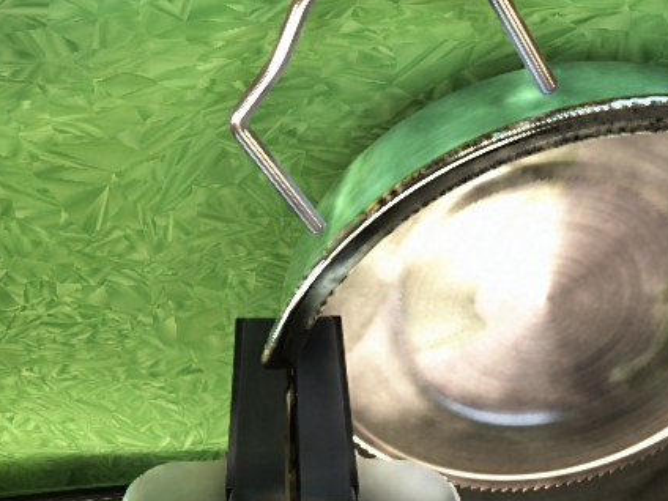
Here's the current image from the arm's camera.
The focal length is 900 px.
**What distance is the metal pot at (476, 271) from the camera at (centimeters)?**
about 15cm

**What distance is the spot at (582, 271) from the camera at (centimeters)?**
about 15cm

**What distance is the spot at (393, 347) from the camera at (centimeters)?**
about 16cm

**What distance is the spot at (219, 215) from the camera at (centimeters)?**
about 15cm

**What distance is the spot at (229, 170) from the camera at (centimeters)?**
about 14cm

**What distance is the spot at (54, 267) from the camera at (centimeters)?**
about 15cm

